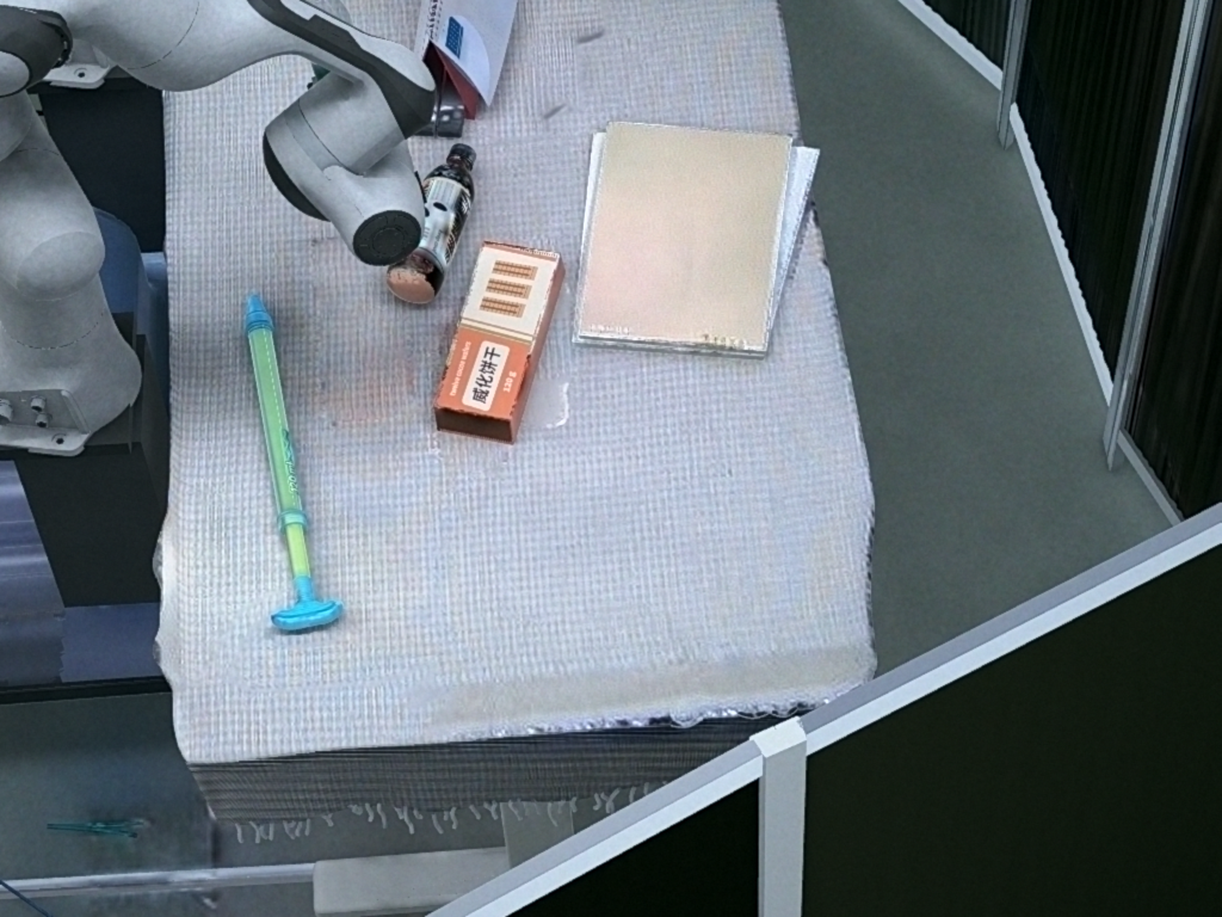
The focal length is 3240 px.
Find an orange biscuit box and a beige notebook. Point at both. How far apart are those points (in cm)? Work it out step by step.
Orange biscuit box: at (471, 395), depth: about 341.7 cm
Beige notebook: at (722, 235), depth: about 354.0 cm
Offset in the image plane: about 32.1 cm
Depth offset = 354.0 - 341.7 = 12.3 cm
Distance = sqrt(offset in the image plane^2 + depth offset^2) = sqrt(32.1^2 + 12.3^2) = 34.4 cm
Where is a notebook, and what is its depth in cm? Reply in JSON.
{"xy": [600, 139], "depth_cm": 363.0}
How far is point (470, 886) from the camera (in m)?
3.92
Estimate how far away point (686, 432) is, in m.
3.42
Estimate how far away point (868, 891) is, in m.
2.34
